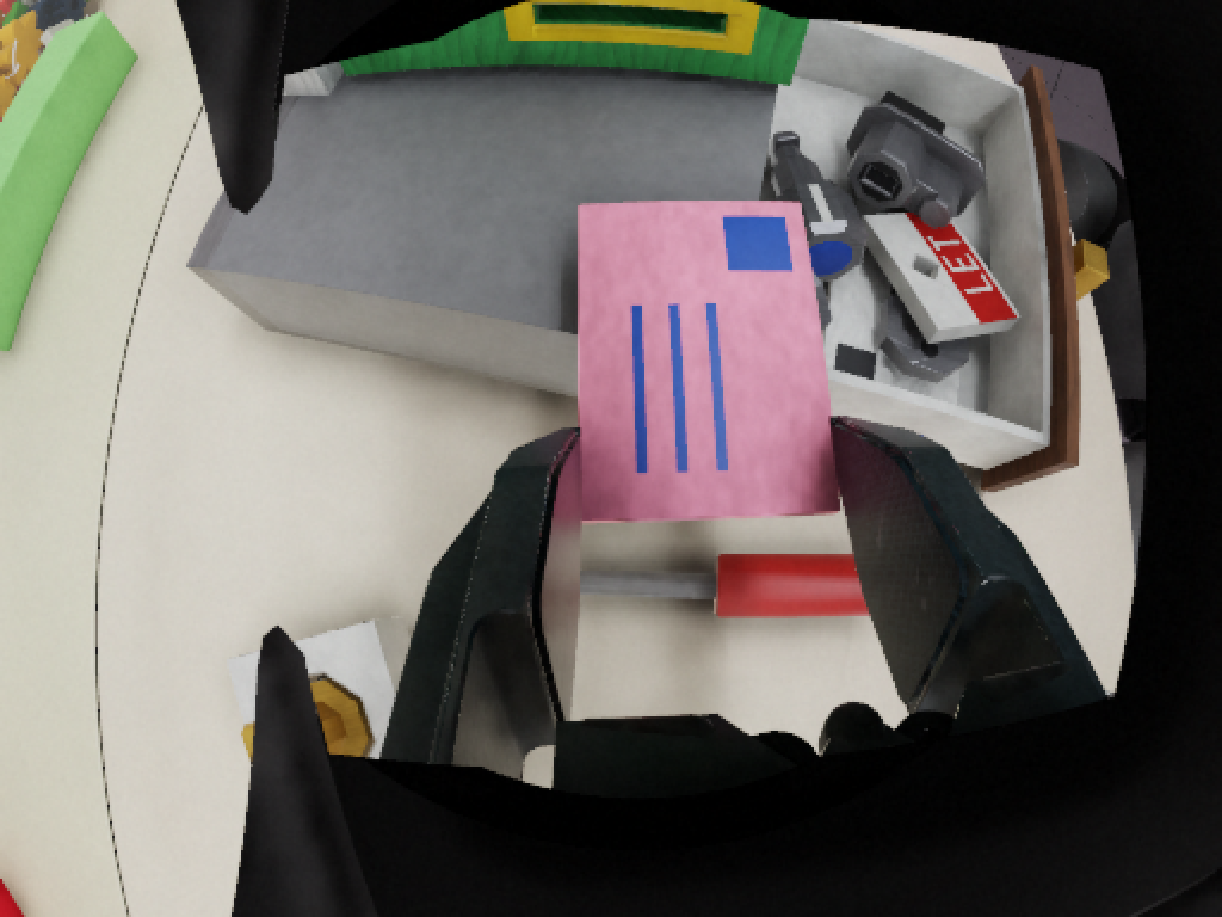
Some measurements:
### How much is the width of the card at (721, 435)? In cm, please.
4.6 centimeters

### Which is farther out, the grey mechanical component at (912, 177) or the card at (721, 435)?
The grey mechanical component

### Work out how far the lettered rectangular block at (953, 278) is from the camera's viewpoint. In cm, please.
16.4 centimeters

